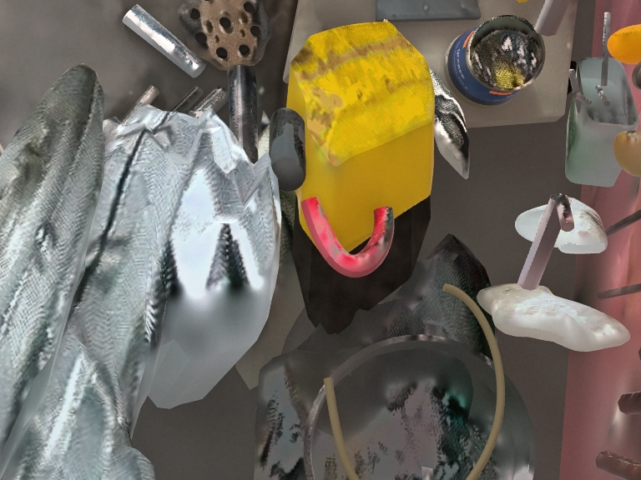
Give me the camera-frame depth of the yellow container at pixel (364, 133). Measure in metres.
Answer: 1.47 m
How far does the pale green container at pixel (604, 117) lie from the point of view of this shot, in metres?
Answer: 1.58 m
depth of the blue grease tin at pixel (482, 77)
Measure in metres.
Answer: 1.53 m
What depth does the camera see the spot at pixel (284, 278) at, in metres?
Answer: 1.57 m
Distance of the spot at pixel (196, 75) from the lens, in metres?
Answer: 1.67 m
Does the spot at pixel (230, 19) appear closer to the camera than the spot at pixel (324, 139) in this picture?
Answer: no
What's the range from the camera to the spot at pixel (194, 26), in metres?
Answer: 1.68 m
